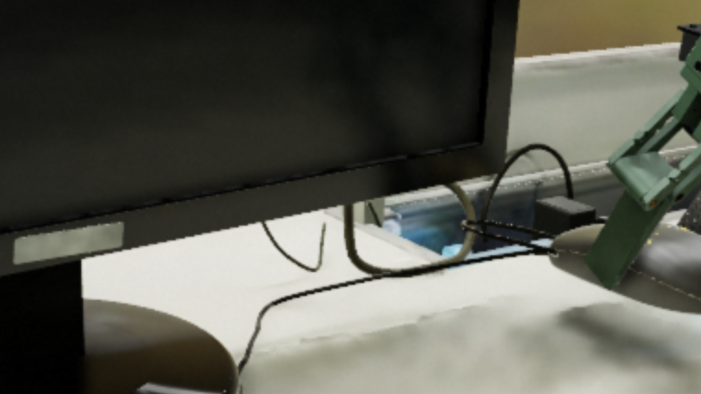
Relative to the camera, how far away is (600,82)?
3.551 feet

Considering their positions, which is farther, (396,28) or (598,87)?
(598,87)

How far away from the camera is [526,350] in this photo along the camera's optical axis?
0.707 metres

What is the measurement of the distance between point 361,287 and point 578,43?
1.525ft

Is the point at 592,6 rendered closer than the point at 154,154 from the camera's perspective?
No

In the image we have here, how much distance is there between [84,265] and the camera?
2.685 ft

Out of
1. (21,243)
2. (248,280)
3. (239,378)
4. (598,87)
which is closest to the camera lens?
(21,243)

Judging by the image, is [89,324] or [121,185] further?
[89,324]

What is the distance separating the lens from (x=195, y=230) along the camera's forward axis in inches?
24.20

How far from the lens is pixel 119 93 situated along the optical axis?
1.886ft

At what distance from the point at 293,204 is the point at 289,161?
0.022 m

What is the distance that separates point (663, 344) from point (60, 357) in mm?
334

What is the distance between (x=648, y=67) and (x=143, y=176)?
640mm

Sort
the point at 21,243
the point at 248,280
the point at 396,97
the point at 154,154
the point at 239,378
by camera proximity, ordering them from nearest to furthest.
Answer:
the point at 21,243 < the point at 154,154 < the point at 239,378 < the point at 396,97 < the point at 248,280

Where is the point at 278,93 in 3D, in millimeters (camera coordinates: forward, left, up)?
(633, 36, 51)

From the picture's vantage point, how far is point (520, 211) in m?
1.047

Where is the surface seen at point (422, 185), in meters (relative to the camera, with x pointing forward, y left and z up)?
(0.708, -0.040, 0.006)

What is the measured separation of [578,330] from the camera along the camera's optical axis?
2.422 feet

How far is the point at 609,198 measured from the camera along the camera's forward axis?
1.106 metres

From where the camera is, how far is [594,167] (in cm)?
107.3

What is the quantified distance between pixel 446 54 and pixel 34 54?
24.6cm

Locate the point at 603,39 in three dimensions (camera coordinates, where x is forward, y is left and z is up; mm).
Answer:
(1183, -235, 146)

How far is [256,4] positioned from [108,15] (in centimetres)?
7.9
